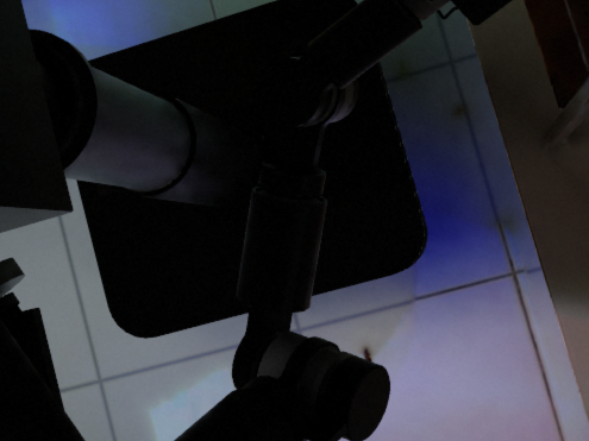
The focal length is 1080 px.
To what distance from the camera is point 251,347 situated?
1.04m

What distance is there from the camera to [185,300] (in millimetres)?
2095

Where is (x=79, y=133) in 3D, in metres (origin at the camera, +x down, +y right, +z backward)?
(-0.090, -0.225, -1.116)

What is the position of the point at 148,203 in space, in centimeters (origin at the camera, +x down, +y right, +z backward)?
(-3.3, -28.7, -211.0)

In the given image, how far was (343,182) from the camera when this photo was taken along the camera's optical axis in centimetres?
205.1

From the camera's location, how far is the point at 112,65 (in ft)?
6.98

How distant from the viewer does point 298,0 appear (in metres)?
2.07

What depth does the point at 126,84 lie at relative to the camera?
1.33 meters

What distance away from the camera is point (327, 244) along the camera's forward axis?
205.4cm

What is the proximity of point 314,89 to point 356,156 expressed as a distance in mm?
1092

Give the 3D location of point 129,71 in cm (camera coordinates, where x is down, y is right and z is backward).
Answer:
(-29.4, -32.8, -212.1)

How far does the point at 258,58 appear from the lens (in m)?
2.08

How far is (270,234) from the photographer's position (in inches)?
39.65
